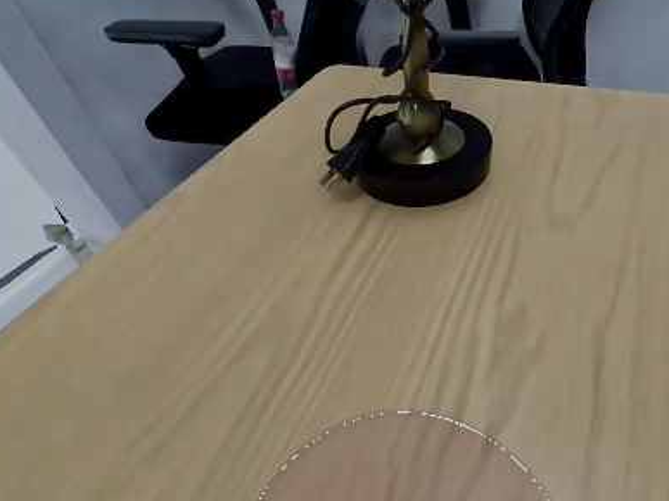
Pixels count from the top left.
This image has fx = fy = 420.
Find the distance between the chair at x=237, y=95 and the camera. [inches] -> About 50.5 inches.
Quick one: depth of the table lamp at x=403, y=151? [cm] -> About 36.0 centimeters.
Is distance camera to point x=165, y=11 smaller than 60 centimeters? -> No.
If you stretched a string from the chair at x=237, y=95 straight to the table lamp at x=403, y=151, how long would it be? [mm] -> About 1039 millimeters.
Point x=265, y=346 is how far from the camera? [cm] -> About 28.2 centimeters.
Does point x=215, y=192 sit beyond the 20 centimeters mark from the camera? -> Yes.
